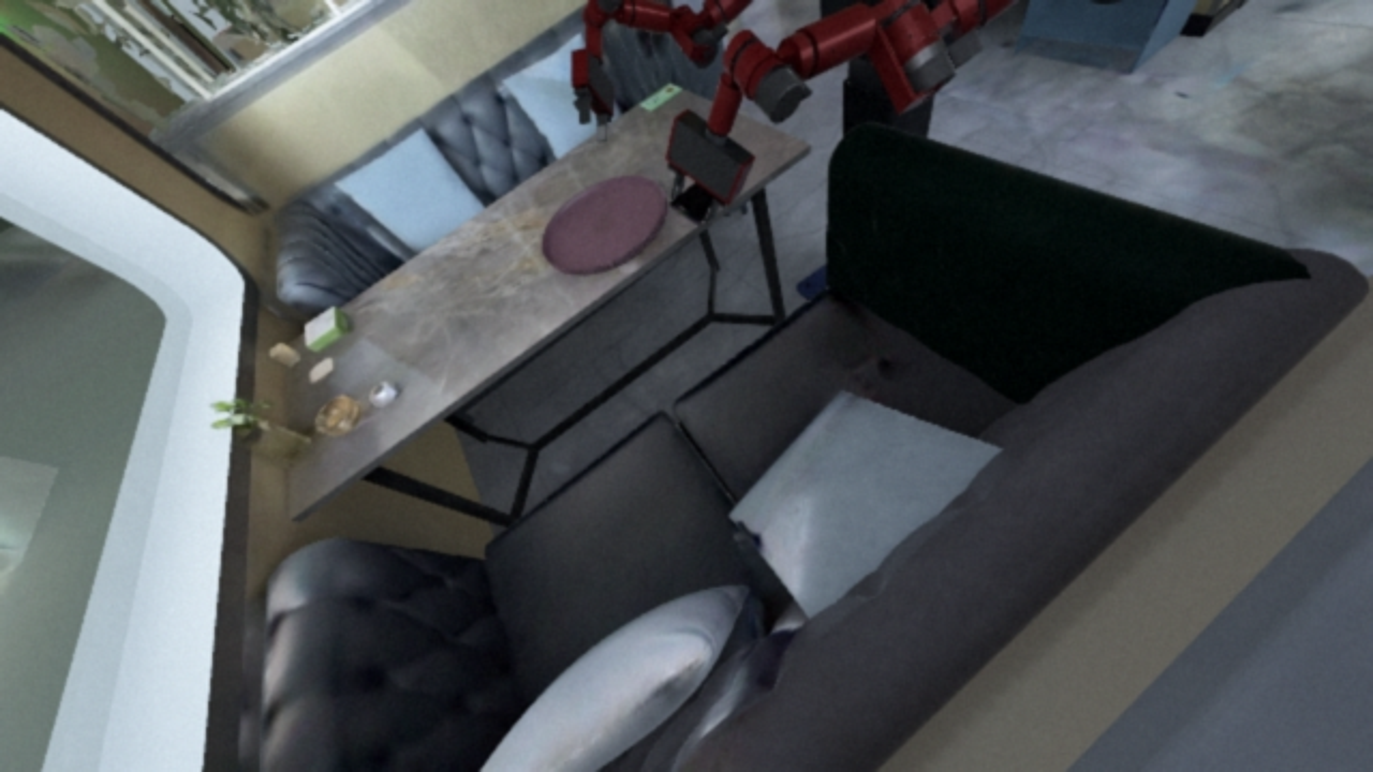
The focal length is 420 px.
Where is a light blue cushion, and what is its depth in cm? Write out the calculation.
Location: (419, 196)
Endpoints: (378, 220), (449, 165)
Size in pixels = √((449 − 378)² + (220 − 165)²) = 90 px
True size ≈ 37.2 cm
Distance = focal length × true size / size in pixels = 420 × 37.2 / 90 = 173.6 cm
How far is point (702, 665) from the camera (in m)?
0.494
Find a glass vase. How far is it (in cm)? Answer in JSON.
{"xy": [275, 438], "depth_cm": 97.2}
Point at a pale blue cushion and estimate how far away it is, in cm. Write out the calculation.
Location: (824, 507)
Endpoints: (768, 563), (924, 421)
Size in pixels = √((924 − 768)² + (563 − 421)²) = 211 px
True size ≈ 37.4 cm
Distance = focal length × true size / size in pixels = 420 × 37.4 / 211 = 74.4 cm
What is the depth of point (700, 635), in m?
0.542
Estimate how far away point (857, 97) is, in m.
1.058
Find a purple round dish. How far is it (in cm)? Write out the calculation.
Location: (601, 221)
Endpoints: (543, 253), (664, 193)
Size in pixels = √((664 − 543)² + (253 − 193)²) = 135 px
True size ≈ 35.5 cm
Distance = focal length × true size / size in pixels = 420 × 35.5 / 135 = 110.4 cm
